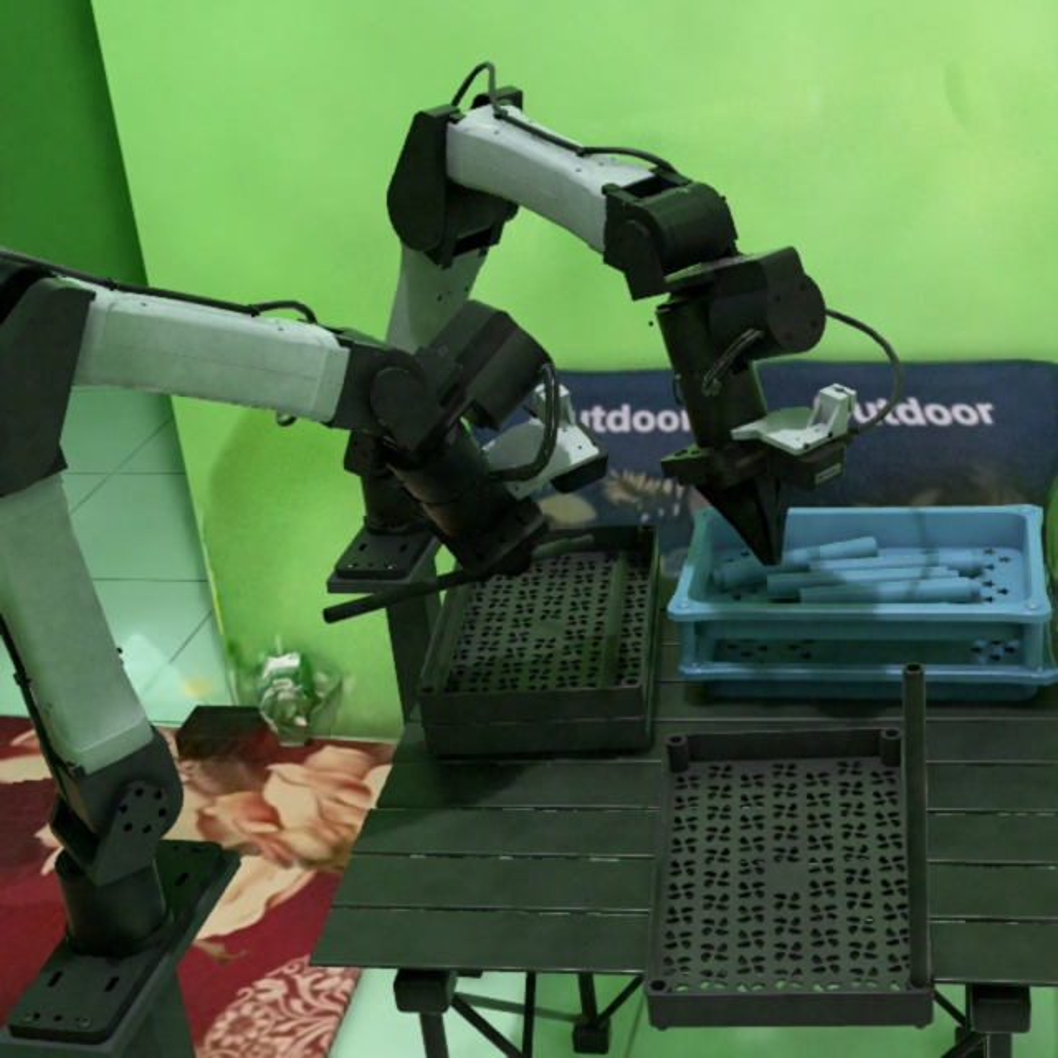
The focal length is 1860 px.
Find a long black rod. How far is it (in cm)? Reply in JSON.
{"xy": [916, 883], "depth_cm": 105.0}
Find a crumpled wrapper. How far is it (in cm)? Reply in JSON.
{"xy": [303, 673], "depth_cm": 238.5}
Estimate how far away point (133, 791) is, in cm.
115.3
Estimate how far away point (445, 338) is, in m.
1.239
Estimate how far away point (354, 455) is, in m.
1.703
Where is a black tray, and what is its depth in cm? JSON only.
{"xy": [774, 749], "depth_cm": 134.3}
